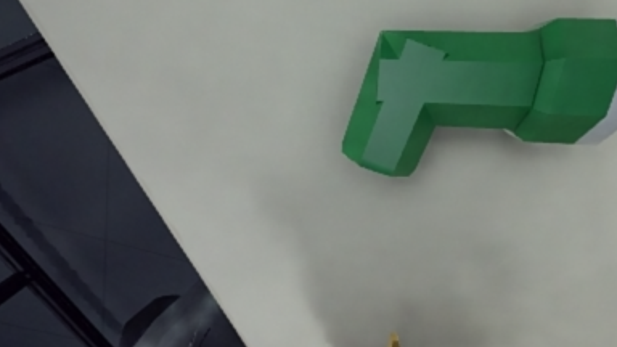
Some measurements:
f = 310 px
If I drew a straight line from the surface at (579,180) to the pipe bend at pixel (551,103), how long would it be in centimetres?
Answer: 5.7 cm
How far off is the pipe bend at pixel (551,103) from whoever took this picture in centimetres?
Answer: 6.7 cm
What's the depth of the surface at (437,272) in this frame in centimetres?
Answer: 11.9 cm
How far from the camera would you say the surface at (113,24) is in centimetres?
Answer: 10.1 cm
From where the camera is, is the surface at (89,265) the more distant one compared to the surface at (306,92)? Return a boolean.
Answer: true
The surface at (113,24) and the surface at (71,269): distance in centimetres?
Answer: 131.2 cm
